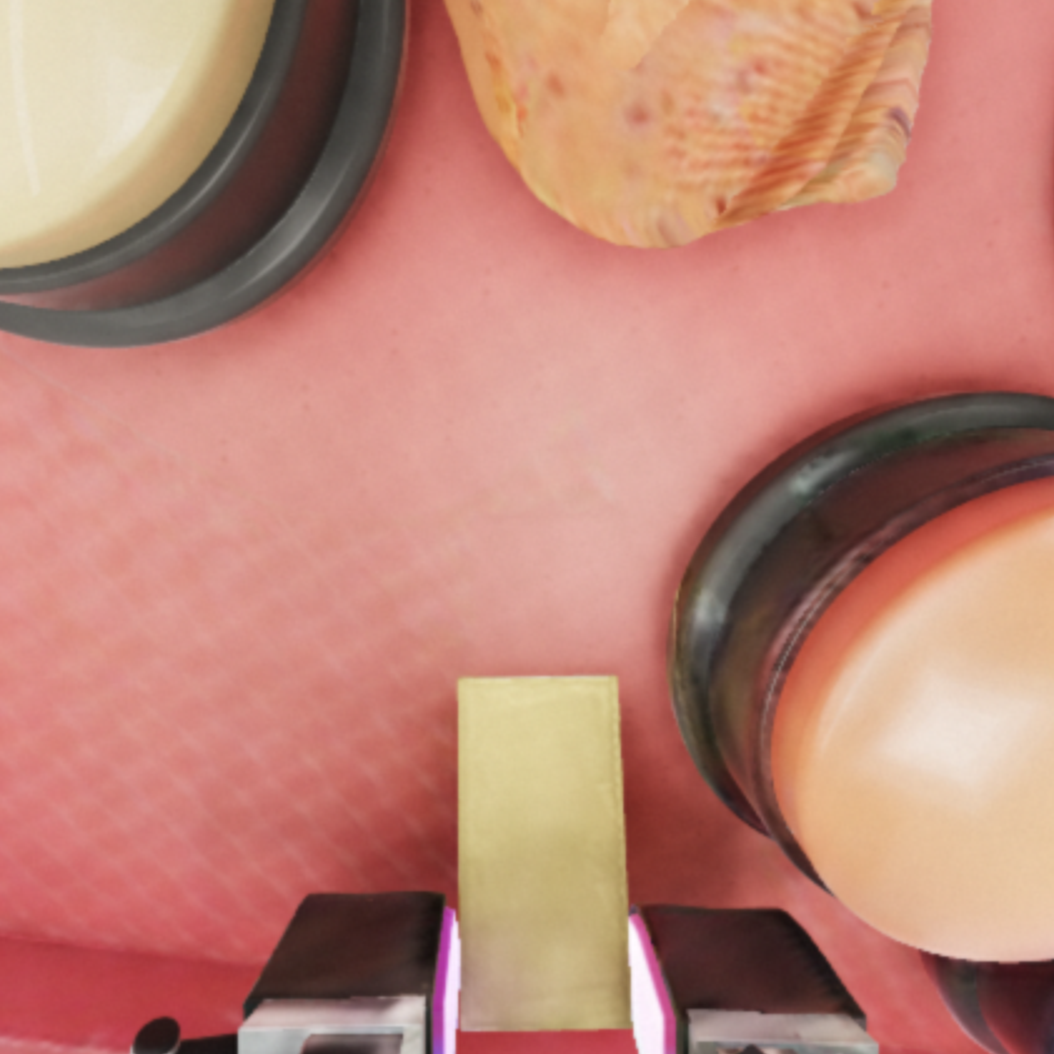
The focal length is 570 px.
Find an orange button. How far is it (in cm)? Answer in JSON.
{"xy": [987, 702], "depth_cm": 6.4}
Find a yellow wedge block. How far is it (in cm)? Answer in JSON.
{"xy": [542, 784], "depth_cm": 10.2}
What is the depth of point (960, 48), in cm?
7.9
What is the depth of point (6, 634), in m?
0.103
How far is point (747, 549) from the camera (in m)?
0.087
